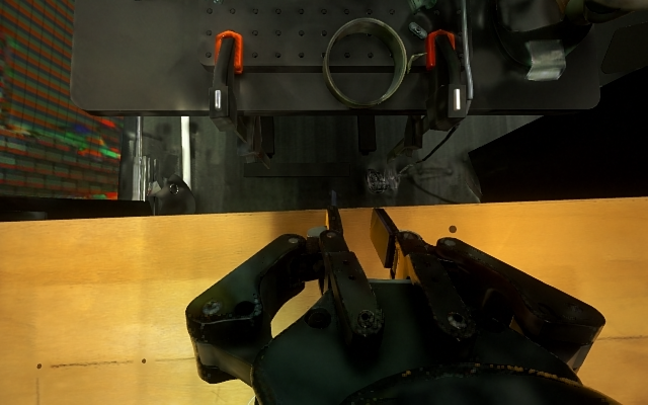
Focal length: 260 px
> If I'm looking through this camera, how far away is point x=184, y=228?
Approximately 26.3 cm.
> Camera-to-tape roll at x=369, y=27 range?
Approximately 26.3 cm.
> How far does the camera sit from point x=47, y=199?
Approximately 66.2 cm.
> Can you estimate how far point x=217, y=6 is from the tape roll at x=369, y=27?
Approximately 17.1 cm.
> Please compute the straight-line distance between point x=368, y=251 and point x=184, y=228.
Approximately 19.1 cm.
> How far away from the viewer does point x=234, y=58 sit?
Approximately 26.7 cm.
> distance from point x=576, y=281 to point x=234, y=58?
Approximately 42.5 cm.
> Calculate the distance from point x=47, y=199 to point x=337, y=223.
Approximately 89.4 cm.
